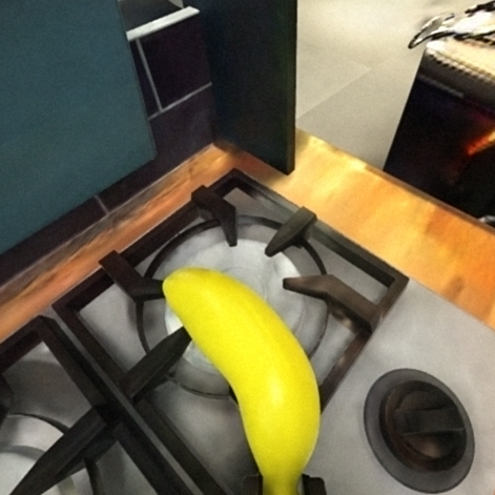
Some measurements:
the stove knob at pixel 414,419 camera distance (centimeters) = 13
the yellow banana at pixel 282,450 camera distance (centimeters) = 10
the cable-covered box at pixel 486,61 camera distance (centimeters) = 53
width of the stove knob at pixel 414,419 in scene (centimeters) = 3
